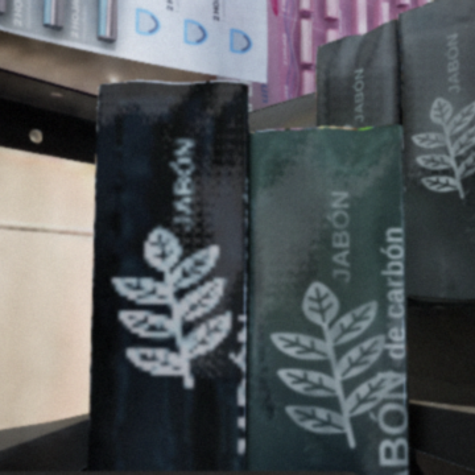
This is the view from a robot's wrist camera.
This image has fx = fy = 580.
With the gripper as reference, pixel (269, 96) sits to the right.
In the wrist view, the vertical jog that puts the tool tip in line with pixel (269, 96) is 5 inches up.
The forward distance from the fingertips along the approach axis to pixel (269, 96) is 14 inches.
